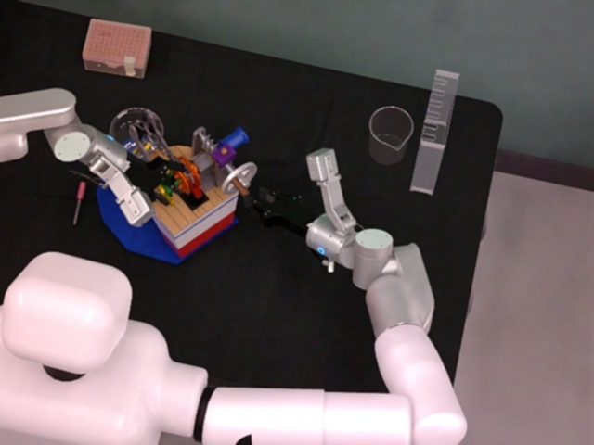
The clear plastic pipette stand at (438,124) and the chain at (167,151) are 0.5 m apart.
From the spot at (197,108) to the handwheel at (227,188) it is 0.3 m.
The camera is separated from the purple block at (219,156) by 2.8 m.
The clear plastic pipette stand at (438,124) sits 2.9 m from the camera.
